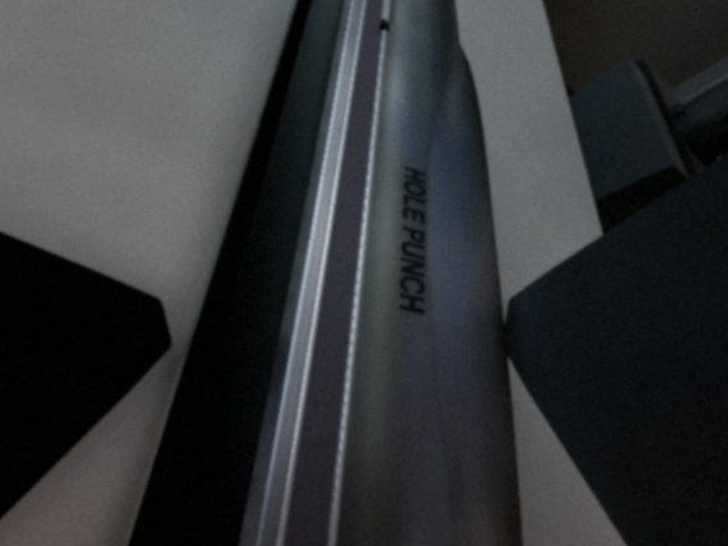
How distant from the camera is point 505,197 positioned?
189 mm

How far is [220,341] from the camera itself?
2.93 inches

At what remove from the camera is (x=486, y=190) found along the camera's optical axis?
0.088 m

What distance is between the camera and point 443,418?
61 millimetres

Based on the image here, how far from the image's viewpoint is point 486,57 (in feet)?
0.785

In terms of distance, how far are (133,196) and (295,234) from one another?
4.5cm

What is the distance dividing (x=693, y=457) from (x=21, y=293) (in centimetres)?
7.7

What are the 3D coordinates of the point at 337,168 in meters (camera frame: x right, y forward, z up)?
(-0.005, 0.075, 0.022)

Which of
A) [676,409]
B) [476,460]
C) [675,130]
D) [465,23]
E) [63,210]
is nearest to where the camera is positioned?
[676,409]

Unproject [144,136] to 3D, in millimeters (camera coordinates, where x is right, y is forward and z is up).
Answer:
(-58, 95, 36)

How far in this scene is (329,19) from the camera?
0.377ft

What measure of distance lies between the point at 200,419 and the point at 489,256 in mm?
68

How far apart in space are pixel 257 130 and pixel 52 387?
7.3 cm

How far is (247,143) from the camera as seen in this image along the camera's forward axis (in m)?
0.112

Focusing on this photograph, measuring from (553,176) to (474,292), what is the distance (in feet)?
0.670

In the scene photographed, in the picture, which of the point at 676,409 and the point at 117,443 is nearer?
the point at 676,409

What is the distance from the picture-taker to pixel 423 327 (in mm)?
66

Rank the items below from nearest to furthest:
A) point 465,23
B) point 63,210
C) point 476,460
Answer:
point 476,460 < point 63,210 < point 465,23

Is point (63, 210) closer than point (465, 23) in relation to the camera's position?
Yes

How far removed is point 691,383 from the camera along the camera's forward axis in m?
0.031

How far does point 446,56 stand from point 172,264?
10.0 cm

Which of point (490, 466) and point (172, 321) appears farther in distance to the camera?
point (172, 321)

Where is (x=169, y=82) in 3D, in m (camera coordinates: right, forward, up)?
(-0.057, 0.104, 0.056)
